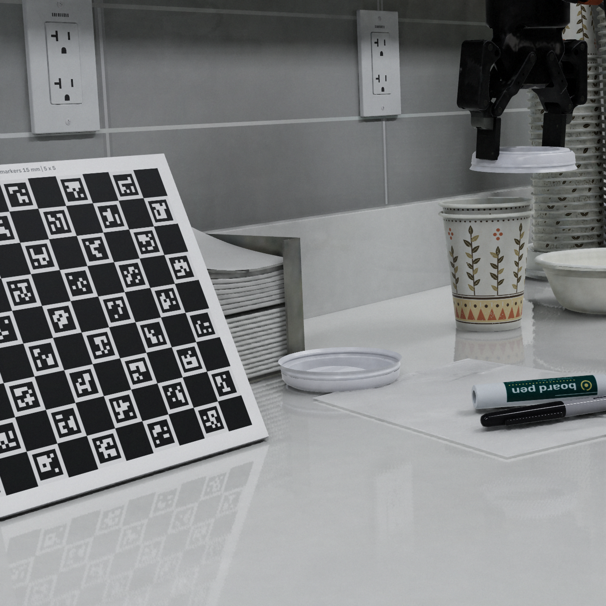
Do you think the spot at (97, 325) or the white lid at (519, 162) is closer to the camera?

The spot at (97, 325)

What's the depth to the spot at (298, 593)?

About 55 centimetres

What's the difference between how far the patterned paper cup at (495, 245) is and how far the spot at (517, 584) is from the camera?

About 59 centimetres

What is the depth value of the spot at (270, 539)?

About 62 centimetres

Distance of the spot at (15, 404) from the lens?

About 69 centimetres

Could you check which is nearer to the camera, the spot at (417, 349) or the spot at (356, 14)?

The spot at (417, 349)

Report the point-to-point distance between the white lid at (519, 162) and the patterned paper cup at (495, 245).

About 9 centimetres

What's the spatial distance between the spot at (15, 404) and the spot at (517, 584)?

About 30 centimetres

